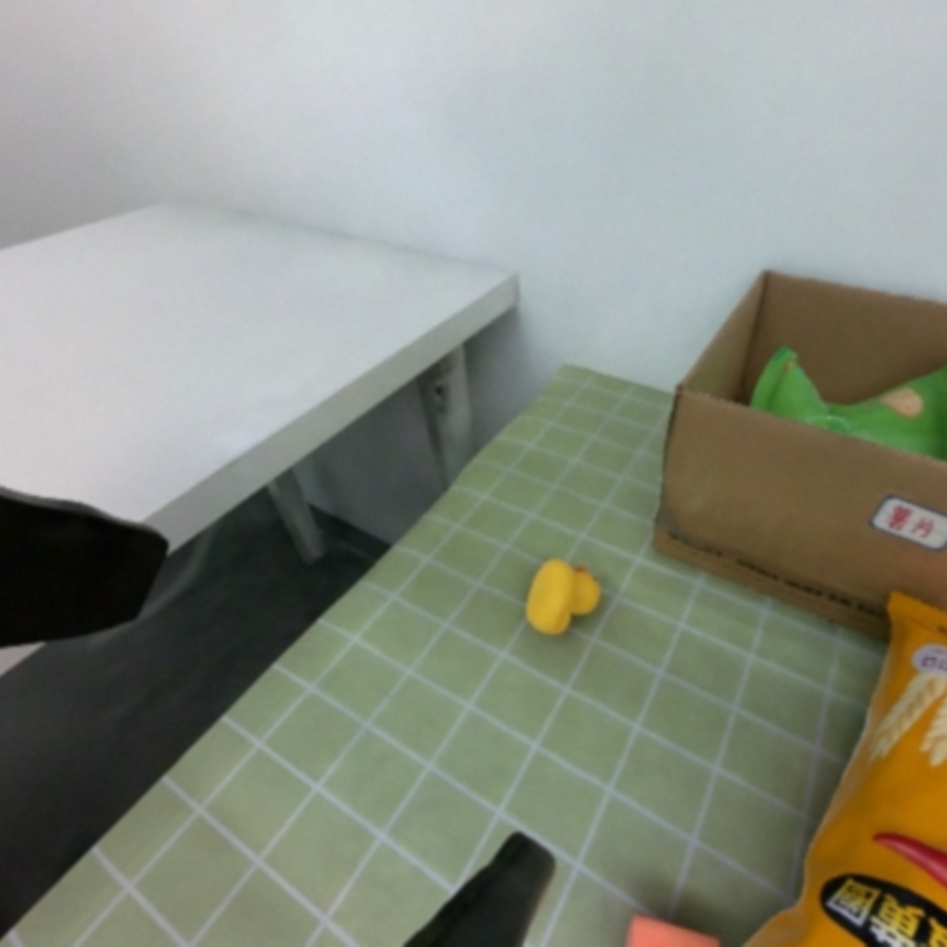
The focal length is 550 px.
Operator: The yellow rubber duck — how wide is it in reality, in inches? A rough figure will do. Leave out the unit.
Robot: 2
